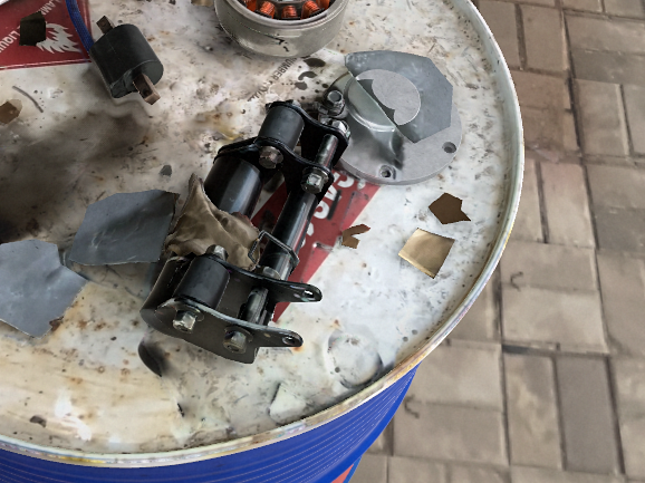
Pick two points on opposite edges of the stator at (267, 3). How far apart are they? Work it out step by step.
Physical size ≈ 11.1 cm
Edge pixels: (215, 3), (348, 3)
Size in the image = 348 − 215 = 133 px
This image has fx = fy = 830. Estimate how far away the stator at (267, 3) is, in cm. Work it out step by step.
Distance from the camera = focal length × physical size / size in the image = 830 × 11.1 / 133 = 69.3 cm
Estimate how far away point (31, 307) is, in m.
0.56
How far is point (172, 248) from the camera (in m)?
0.56
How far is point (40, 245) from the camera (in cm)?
58.9
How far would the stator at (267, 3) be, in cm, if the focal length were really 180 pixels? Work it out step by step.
Distance from the camera = focal length × physical size / size in the image = 180 × 11.1 / 133 = 15.0 cm
